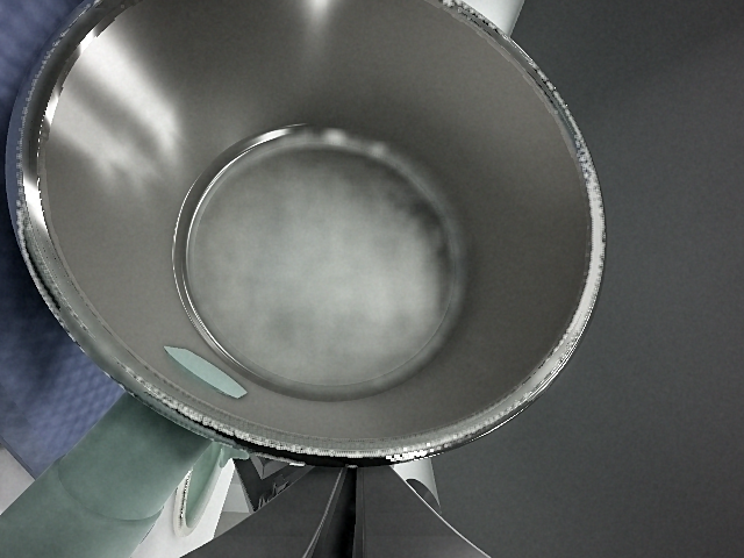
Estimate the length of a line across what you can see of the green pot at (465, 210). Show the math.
Actual size ≈ 14.7 cm
Edge pixels: (32, 279), (604, 279)
Apparent size = 604 - 32 = 572 px
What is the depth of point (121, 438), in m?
0.07
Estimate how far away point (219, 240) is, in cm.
15.3
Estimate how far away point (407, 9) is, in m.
0.12
